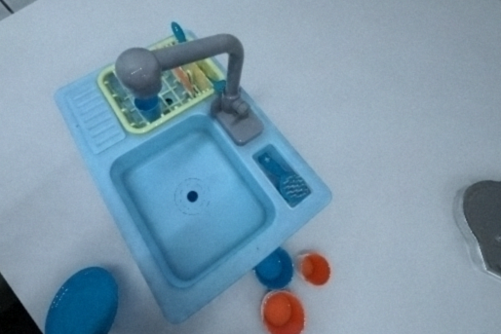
Operator: Do you know how wide the light blue toy sink @ (226, 207) is?
A) 0.131 m
B) 0.265 m
Robot: B
Operator: how far away is the orange mug @ (278, 303) from the camera in this shot
A) 0.522 m
B) 0.243 m
C) 0.356 m
Robot: C
Operator: distance camera the light blue toy sink @ (226, 207)
A) 0.817 m
B) 0.375 m
Robot: B
